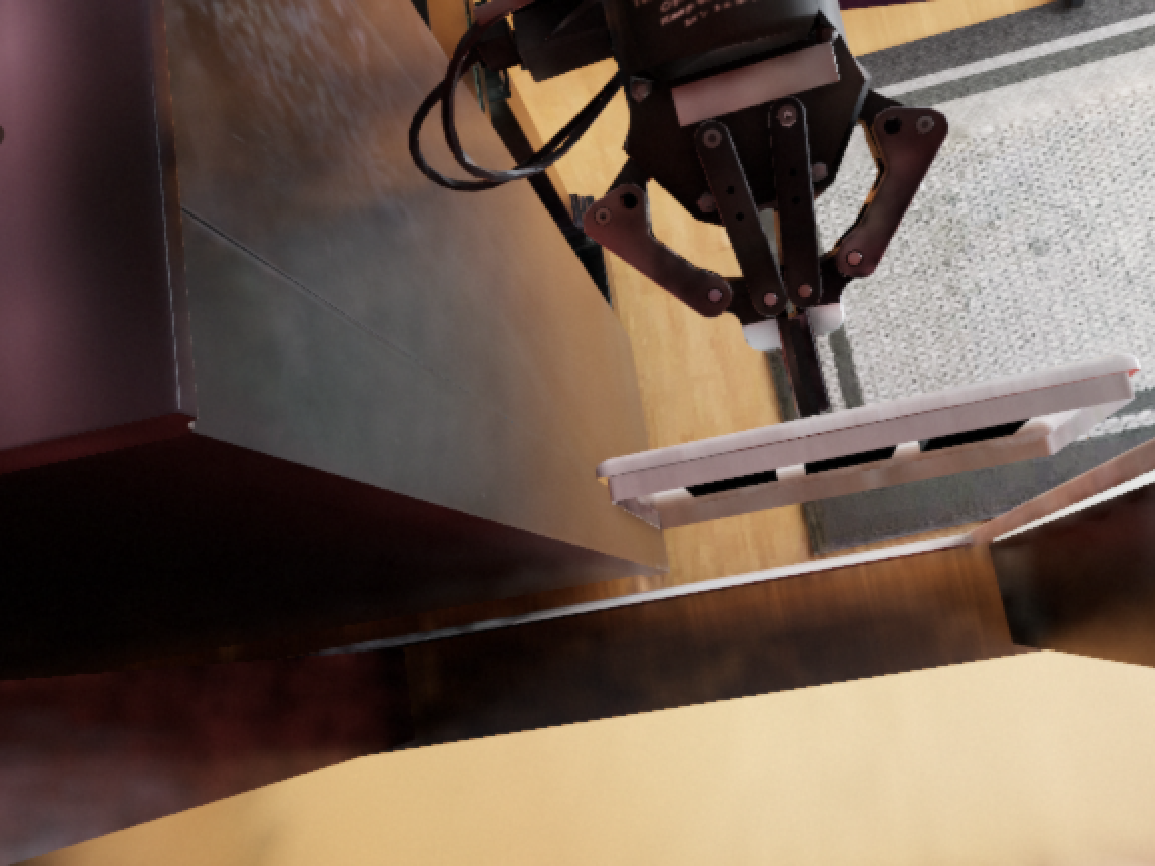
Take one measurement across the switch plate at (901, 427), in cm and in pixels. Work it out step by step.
Real span ≈ 16.4 cm
Edge pixels: (611, 502), (1134, 393)
Span in the image = √((1134 − 611)² + (502 − 393)²) = 534 px
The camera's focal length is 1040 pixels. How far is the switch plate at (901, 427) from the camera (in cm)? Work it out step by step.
Depth = focal length × real span ÷ span in the image = 1040 × 16.4 ÷ 534 = 31.9 cm
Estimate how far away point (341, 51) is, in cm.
55.8
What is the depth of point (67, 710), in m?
0.89
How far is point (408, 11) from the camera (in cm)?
70.3
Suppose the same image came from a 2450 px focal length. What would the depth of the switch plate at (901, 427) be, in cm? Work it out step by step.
Depth = focal length × real span ÷ span in the image = 2450 × 16.4 ÷ 534 = 75.2 cm
